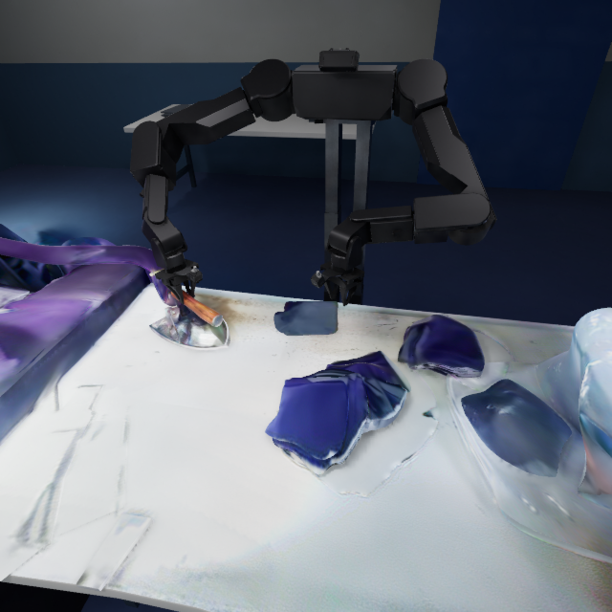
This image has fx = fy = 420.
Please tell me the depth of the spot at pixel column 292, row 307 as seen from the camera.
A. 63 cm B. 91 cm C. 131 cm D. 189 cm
C
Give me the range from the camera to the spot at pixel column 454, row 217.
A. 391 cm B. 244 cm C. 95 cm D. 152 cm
C
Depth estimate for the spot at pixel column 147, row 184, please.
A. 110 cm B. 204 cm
A
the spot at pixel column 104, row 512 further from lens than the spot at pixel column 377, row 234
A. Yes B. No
B
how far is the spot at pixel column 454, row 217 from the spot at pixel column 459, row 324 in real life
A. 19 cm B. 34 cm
B
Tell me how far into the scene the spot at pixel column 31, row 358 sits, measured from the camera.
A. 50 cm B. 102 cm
B
